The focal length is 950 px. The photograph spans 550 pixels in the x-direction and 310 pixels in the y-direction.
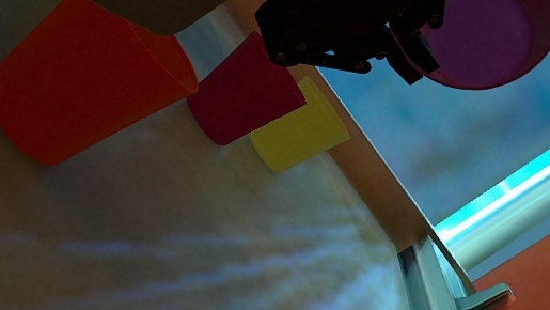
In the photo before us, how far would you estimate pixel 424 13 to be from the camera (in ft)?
1.34

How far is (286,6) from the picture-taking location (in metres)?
0.40

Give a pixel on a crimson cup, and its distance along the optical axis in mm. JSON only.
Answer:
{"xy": [236, 84], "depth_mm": 767}

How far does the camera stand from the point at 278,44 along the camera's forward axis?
390mm

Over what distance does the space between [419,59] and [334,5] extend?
59 mm

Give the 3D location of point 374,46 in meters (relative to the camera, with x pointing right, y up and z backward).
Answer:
(0.043, 0.047, -0.411)

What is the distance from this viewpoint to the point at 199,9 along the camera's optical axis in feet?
0.83

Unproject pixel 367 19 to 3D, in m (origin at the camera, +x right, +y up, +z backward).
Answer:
(0.038, 0.056, -0.391)

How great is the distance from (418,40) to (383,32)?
0.052 feet

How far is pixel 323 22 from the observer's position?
0.39 metres

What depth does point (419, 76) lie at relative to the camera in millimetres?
430

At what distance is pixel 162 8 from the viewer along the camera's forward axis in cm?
24.9

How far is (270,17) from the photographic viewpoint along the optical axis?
0.40 m

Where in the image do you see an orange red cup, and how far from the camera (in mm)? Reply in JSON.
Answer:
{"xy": [107, 82], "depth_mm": 415}

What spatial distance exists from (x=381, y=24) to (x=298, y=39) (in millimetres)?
36
